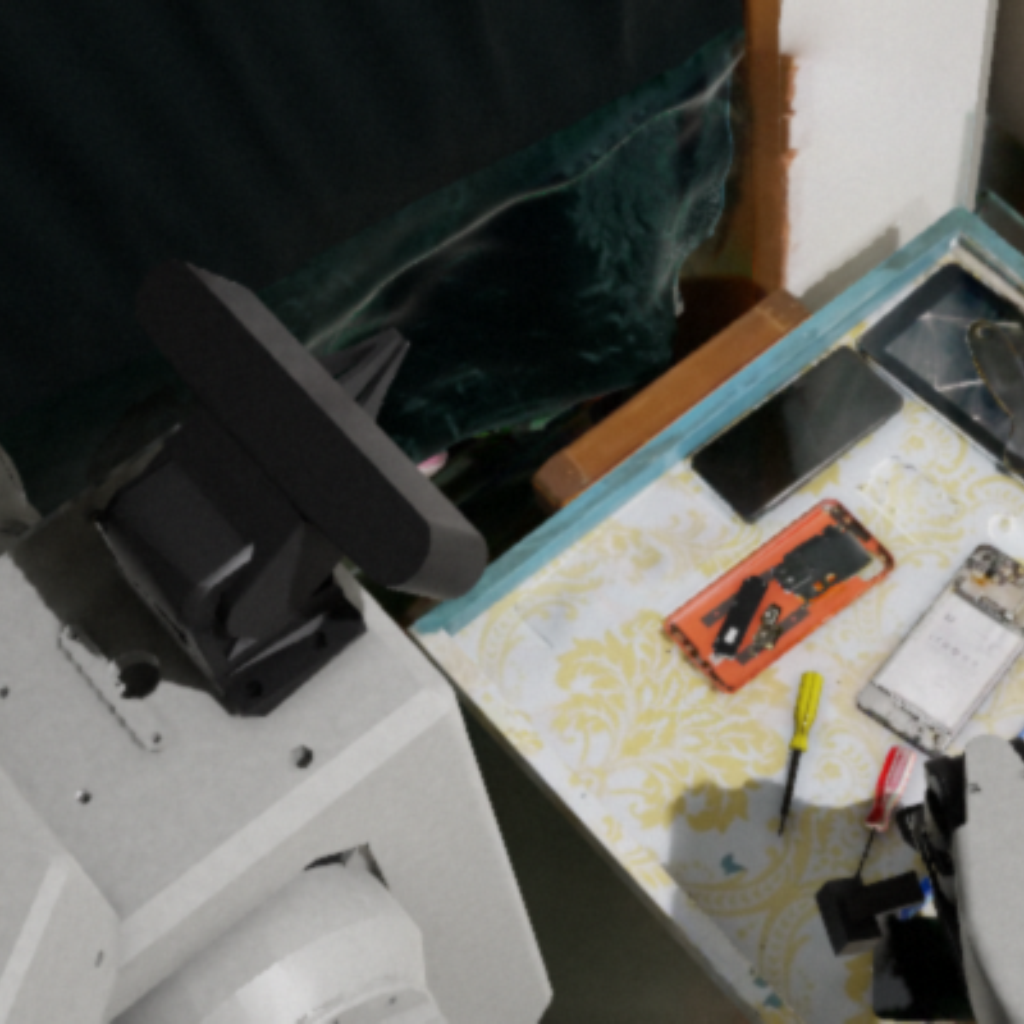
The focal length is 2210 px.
[request] Please report the distance between the lens and the black tablet. In m, please. No need to be exact. Tell me briefly.
[reply] Looks like 1.7 m.
[request] Can you tell how far the yellow screwdriver at (807, 710) is from the camera? In m, please. No need to be exact. Tell me briefly.
[reply] It's 1.6 m away.
[request] How far is the phone at (933, 707) from me, looking through this camera? In m, please. No need to be exact. Tell me briefly.
[reply] About 1.6 m.
